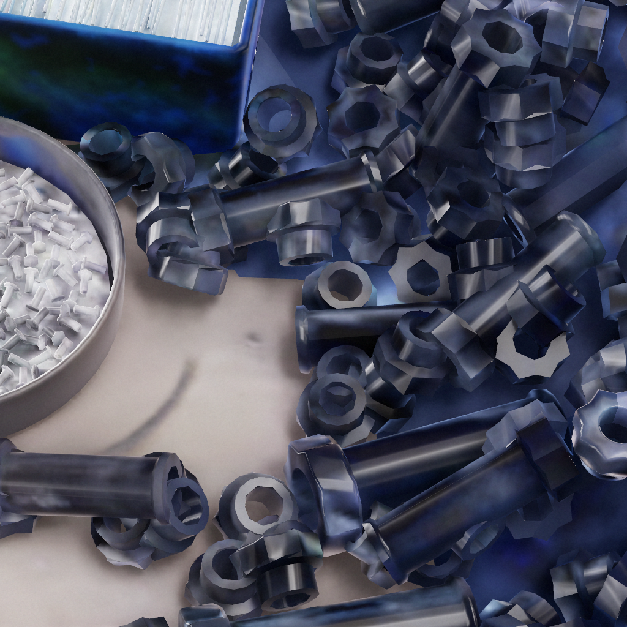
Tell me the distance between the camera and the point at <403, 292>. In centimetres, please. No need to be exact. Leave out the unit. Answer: 50
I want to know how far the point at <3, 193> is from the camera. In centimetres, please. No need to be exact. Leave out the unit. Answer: 52
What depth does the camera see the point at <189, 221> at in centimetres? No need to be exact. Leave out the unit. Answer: 50
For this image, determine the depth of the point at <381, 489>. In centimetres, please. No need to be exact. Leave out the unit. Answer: 46
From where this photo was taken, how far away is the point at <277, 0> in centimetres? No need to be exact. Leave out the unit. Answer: 53
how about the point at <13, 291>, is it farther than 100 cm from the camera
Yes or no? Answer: no
